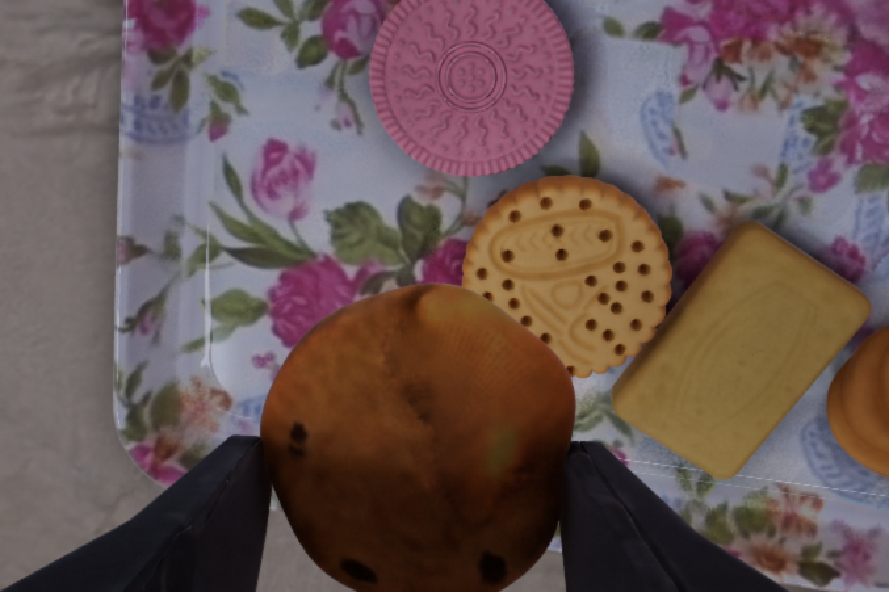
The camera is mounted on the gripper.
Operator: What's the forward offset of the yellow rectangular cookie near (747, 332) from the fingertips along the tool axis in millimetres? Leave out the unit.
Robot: 73
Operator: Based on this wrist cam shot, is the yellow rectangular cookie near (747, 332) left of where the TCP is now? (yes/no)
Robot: no
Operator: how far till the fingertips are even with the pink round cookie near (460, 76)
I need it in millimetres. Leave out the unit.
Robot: 105
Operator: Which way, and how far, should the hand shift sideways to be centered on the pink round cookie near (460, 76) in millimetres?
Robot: right: 7
